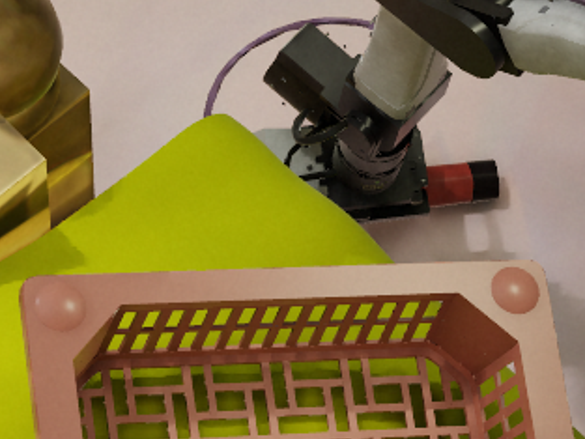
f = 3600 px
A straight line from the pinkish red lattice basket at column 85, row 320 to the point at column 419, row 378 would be 0.26 metres long.
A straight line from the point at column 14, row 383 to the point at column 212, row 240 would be 0.22 metres long.
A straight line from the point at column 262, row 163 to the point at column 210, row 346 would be 0.22 metres long.
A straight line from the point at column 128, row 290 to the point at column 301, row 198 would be 0.27 metres long.
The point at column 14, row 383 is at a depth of 2.37 metres.
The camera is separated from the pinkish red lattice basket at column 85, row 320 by 2.29 metres.
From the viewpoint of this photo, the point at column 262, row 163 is 2.56 metres away.
